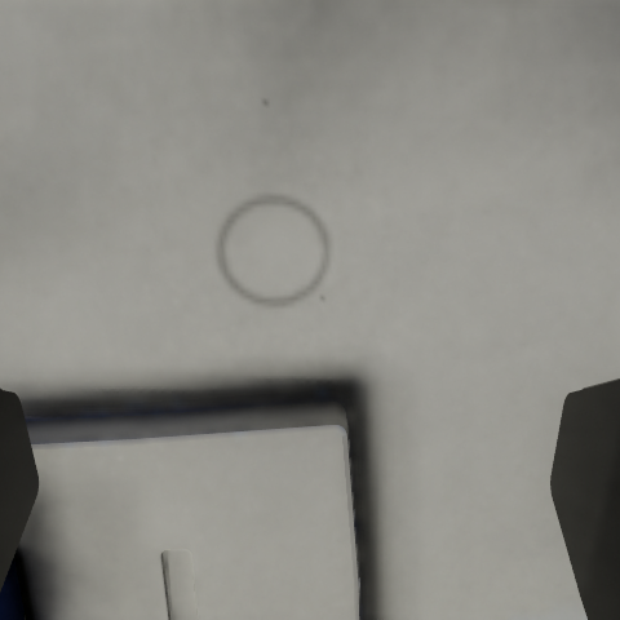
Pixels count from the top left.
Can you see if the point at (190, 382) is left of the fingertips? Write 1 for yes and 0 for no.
1
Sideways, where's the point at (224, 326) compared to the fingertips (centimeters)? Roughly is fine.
1 to the left
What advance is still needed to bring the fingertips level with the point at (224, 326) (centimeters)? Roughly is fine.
4
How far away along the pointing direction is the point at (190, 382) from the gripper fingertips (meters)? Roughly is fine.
0.04
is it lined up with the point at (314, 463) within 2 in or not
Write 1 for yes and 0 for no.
1
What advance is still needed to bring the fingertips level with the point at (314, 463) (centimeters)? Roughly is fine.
3
